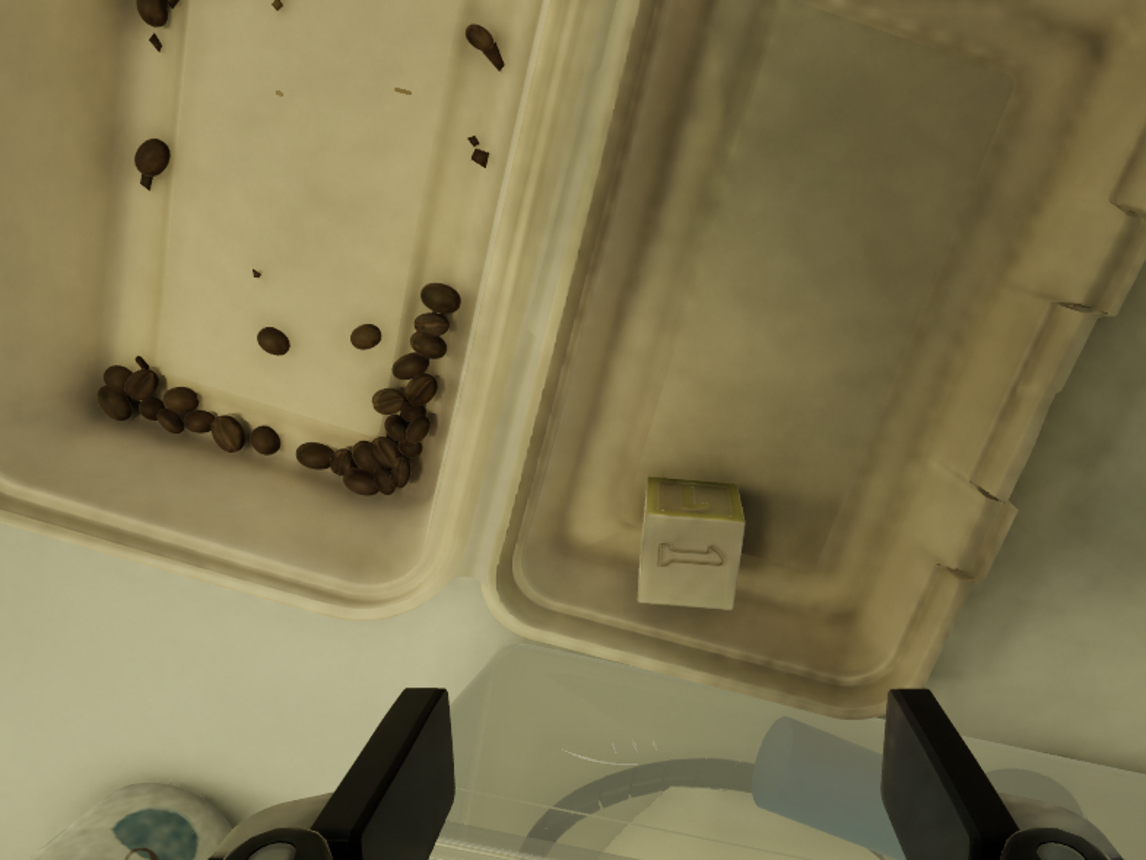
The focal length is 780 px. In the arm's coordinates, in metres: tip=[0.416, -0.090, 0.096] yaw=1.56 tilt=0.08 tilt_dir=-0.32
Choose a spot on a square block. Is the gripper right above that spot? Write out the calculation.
Square block: pixel (673, 532)
Spot straight below the gripper: (676, 531)
Offset right in the image ≈ -0.001 m
Offset up in the image ≈ 0.000 m
Image right, in the arm's axes = (cos(yaw), sin(yaw)) = (cos(1.56), sin(1.56)) = (0.011, 1.000)
Image up, in the arm's axes = (-sin(yaw), cos(yaw)) = (-1.000, 0.011)
Move = offset right · image right + offset up · image up = -0.001 · (0.011, 1.000) + 0.000 · (-1.000, 0.011) = (0.000, -0.001) m
New position = tip + move = (0.416, -0.090) + (0.000, -0.001) = (0.416, -0.091) m
Length of the move = √(0.000² + (-0.001)²) = 0.001 m
Lined up (within 0.02 m)? 0.001 < 0.02, so yes
